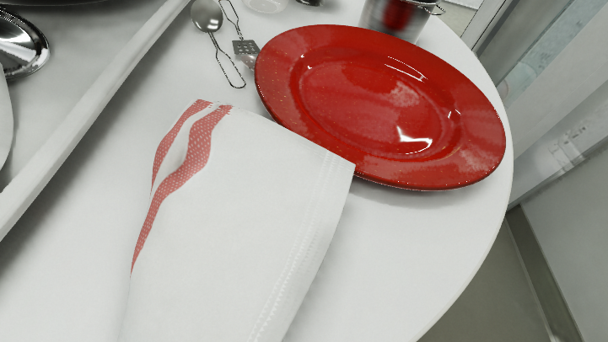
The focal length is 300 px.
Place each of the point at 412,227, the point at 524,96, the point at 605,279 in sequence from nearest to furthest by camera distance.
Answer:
the point at 412,227
the point at 605,279
the point at 524,96

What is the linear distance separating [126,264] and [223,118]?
10.2 cm

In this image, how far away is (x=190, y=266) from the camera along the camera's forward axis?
141mm

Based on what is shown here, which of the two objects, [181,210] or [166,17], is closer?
[181,210]

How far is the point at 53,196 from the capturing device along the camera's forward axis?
0.184 metres

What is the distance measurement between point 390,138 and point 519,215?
1.223m

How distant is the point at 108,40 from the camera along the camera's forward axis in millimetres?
286

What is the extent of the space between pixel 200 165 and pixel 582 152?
1.265m

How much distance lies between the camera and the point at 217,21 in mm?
347

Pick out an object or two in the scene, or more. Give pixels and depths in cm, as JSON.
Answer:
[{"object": "red plate", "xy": [359, 72], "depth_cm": 35.3}, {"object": "small ladle", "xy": [213, 18], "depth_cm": 34.6}, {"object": "white towel", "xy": [257, 215], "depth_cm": 16.3}, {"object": "metal spatula", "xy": [236, 50], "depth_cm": 32.1}]

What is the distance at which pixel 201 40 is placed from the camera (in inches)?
13.00

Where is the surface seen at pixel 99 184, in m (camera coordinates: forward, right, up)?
(0.195, -0.136, -0.009)

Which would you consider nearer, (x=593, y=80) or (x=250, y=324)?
(x=250, y=324)

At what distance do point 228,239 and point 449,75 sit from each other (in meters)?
0.332

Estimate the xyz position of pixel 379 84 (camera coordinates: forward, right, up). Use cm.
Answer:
(34.2, 8.6, 10.0)

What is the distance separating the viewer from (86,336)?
0.471ft

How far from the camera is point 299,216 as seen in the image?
0.163 m

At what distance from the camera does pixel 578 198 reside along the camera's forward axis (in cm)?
99.6
